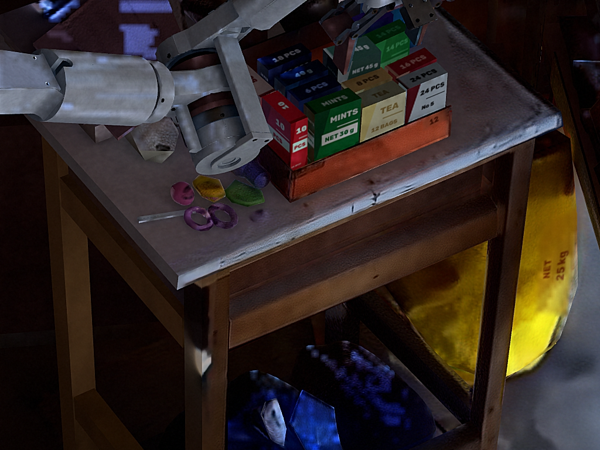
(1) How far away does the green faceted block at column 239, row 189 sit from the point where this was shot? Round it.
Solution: 2.5 meters
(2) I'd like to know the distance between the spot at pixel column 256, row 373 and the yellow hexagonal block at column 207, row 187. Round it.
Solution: 0.5 meters
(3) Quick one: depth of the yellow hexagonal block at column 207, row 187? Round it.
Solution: 2.5 meters
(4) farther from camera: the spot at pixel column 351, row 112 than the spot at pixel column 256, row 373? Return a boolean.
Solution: false
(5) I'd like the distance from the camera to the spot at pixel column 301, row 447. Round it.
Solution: 2.9 meters
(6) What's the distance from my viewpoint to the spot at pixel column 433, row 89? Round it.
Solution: 2.5 meters
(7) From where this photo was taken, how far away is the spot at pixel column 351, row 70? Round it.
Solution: 2.5 meters
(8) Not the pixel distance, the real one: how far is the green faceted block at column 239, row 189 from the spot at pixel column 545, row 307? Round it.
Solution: 1.0 meters
